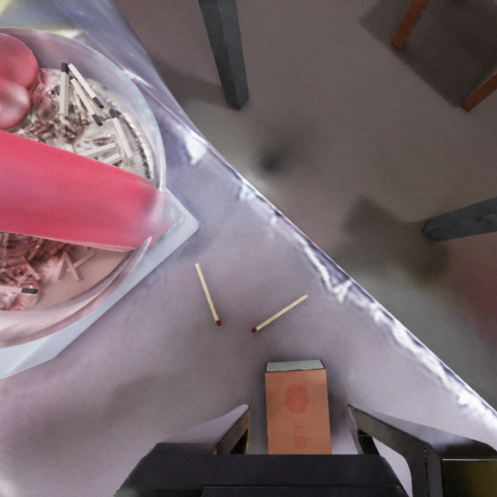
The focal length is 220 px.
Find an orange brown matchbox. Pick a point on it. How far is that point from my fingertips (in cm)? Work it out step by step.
Where the fingertips would meet: pixel (299, 415), depth ≈ 12.8 cm
Orange brown matchbox: pixel (290, 435), depth ≈ 12.2 cm
Forward = object depth - fingertip depth = 12.2 - 12.8 = -0.6 cm
Right of the fingertips ≈ -0.5 cm
Down from the fingertips ≈ 0.7 cm
Straight-line distance = sqrt(forward^2 + right^2 + down^2) = sqrt((-0.6)^2 + (-0.5)^2 + 0.7^2) = 1.0 cm
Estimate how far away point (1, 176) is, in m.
0.046
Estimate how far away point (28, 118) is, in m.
0.108
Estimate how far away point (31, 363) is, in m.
0.119
